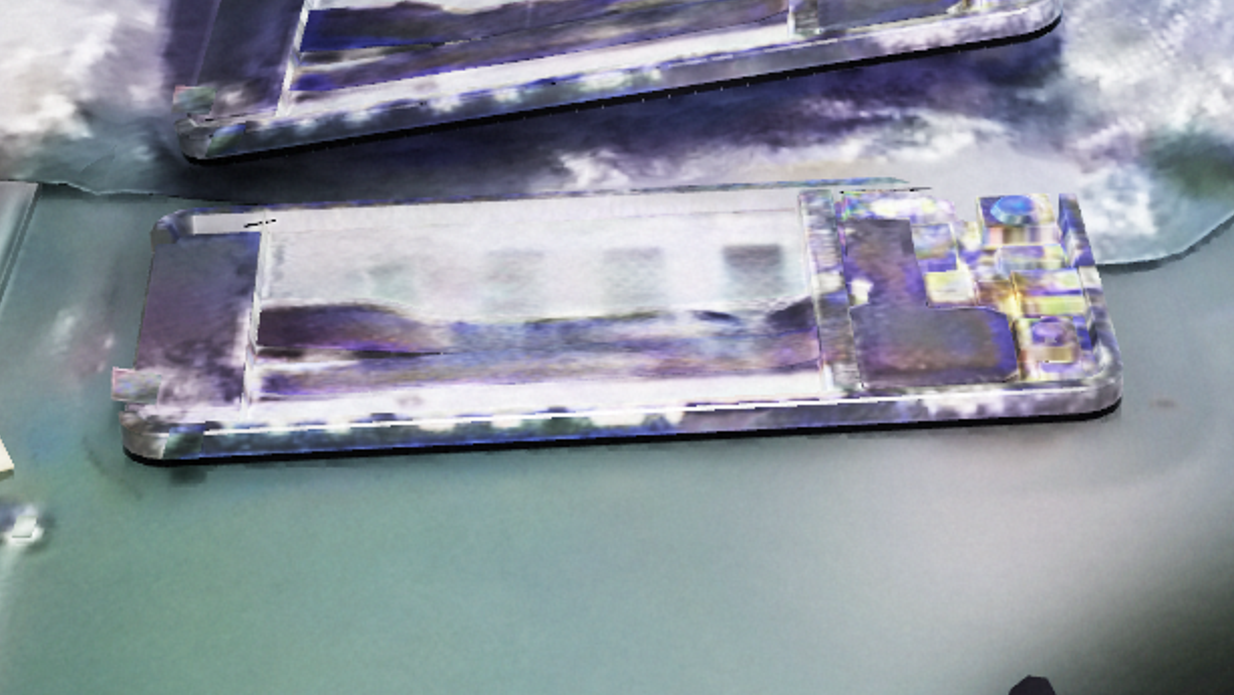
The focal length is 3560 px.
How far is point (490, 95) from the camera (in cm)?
64.3
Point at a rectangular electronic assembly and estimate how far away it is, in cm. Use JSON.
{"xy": [677, 264], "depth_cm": 62.1}
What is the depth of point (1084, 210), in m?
0.633
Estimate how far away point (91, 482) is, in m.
0.572
